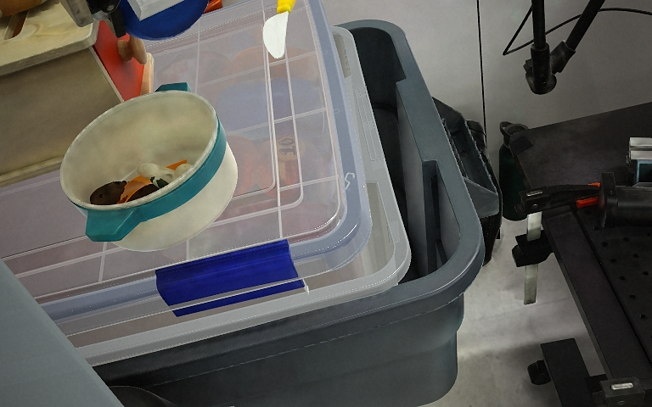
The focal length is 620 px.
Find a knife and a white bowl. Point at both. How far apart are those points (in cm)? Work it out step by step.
Knife: at (272, 29), depth ≈ 63.1 cm
White bowl: at (174, 114), depth ≈ 51.0 cm
Gap across the image ≈ 12.7 cm
Depth gap = 63.1 - 51.0 = 12.1 cm
Distance = √(gap across the image² + depth gap²) = √(12.7² + 12.1²) = 17.5 cm
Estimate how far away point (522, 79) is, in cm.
151.8
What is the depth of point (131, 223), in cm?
41.7
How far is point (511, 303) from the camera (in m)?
1.520
